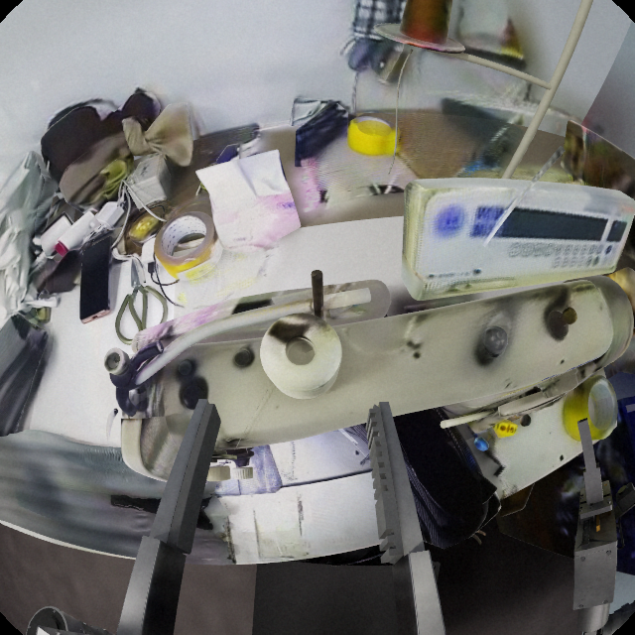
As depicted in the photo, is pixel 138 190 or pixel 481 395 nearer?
pixel 481 395

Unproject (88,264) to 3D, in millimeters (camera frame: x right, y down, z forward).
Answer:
(-441, -102, 452)

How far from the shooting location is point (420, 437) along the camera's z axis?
309 mm

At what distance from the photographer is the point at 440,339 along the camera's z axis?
181mm

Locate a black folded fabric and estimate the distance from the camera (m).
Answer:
(444,487), 0.282 m

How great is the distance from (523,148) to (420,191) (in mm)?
376

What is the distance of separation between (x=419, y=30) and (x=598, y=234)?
281mm

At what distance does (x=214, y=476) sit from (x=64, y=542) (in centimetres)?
47.0

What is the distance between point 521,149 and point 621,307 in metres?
0.285

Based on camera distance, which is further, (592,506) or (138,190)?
(138,190)

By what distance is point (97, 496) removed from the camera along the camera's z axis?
0.307 metres

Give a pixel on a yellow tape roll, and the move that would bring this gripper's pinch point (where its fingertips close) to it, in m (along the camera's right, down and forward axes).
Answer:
(187, 222), offset (-0.215, -0.199, 0.356)

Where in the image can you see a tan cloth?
(177, 116)

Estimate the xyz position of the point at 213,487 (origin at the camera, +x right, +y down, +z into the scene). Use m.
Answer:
(-0.132, 0.217, 0.322)

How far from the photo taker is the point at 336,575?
1.897 ft

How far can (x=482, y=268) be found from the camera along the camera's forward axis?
0.176 metres

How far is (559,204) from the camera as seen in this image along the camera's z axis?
5.69 inches

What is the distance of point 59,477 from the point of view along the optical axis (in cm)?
30.6

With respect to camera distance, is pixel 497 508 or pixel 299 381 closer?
pixel 299 381

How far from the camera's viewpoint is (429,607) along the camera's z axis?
42 mm
